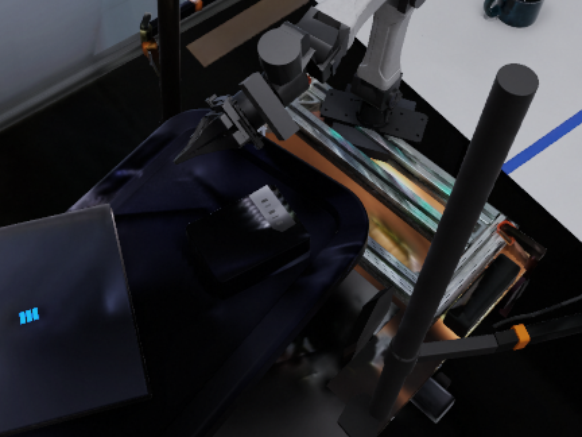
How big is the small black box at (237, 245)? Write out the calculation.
Real span ≈ 16.3 cm
Edge pixels: (199, 265), (297, 216)
Apparent span = √((297 - 199)² + (265 - 216)²) = 110 px
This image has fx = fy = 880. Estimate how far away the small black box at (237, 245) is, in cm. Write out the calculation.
Depth = focal length · real span / apparent span = 880 · 16.3 / 110 = 130.4 cm
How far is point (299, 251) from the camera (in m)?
1.30
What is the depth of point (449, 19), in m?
1.99
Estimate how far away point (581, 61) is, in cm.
191.7
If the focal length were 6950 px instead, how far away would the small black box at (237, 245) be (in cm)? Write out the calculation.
Depth = focal length · real span / apparent span = 6950 · 16.3 / 110 = 1029.9 cm
